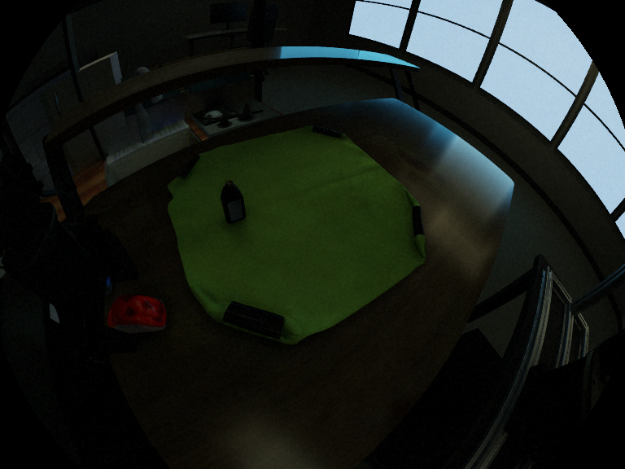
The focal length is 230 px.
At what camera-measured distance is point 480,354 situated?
15.28 inches

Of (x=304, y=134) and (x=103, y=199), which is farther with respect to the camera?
(x=304, y=134)

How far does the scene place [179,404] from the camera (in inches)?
4.76

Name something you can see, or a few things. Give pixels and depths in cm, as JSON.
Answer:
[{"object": "green cloth", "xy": [290, 234], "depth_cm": 22.9}, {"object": "black bottle", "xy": [229, 199], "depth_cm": 19.9}]

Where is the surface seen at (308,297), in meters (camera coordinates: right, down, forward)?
(-0.003, 0.055, 0.191)

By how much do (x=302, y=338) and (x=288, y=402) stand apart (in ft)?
0.18

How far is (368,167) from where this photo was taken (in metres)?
0.32

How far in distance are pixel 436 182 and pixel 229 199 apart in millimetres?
314

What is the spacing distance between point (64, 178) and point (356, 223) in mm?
412

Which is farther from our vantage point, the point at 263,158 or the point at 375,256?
the point at 263,158

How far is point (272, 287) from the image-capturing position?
19.2 centimetres

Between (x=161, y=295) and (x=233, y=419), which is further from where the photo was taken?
(x=161, y=295)

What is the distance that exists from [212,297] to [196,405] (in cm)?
9.4

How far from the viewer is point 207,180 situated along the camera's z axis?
260 mm

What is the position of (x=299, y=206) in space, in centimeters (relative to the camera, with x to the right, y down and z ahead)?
(-1.5, -3.1, 25.2)

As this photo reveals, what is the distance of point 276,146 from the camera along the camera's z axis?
0.32 meters

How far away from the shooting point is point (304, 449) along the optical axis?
0.381ft

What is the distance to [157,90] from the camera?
0.574 feet
